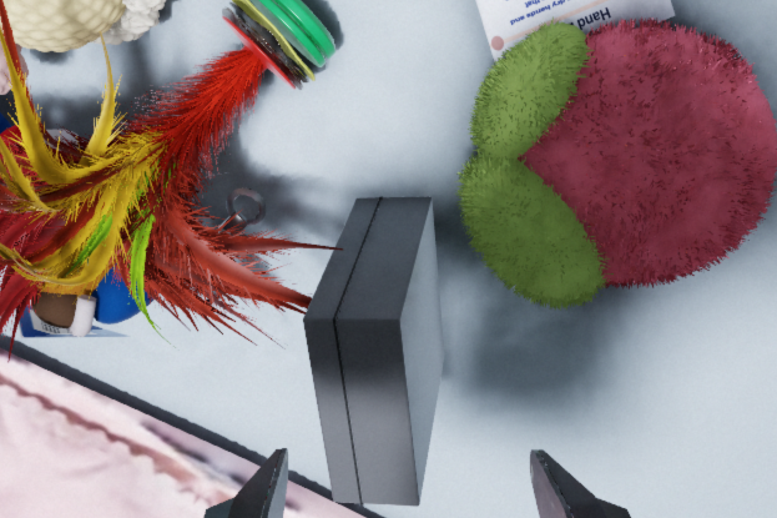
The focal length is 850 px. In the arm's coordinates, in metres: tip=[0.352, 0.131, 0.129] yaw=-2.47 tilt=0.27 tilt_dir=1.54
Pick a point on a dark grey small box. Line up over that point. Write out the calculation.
Dark grey small box: pixel (387, 326)
Going straight down, the gripper lands at: (454, 223)
Error right in the picture ≈ -0.012 m
Error up in the picture ≈ 0.009 m, after correcting for the viewing angle (in raw pixels, the point is below the landing spot)
Picture right, in the arm's axes = (cos(yaw), sin(yaw)) = (cos(-2.47), sin(-2.47)) = (-0.783, -0.622)
Picture up, in the arm's axes = (-sin(yaw), cos(yaw)) = (0.622, -0.783)
Move = error right * picture right + error up * picture up = -0.012 * (-0.783, -0.622) + 0.009 * (0.622, -0.783) = (0.015, 0.000) m
Target = tip + move = (0.352, 0.131) + (0.015, 0.000) = (0.367, 0.131) m
Length of the move = sqrt(0.015^2 + 0.000^2) = 0.015 m
Already lined up (within 0.02 m)? 0.015 < 0.02, so yes
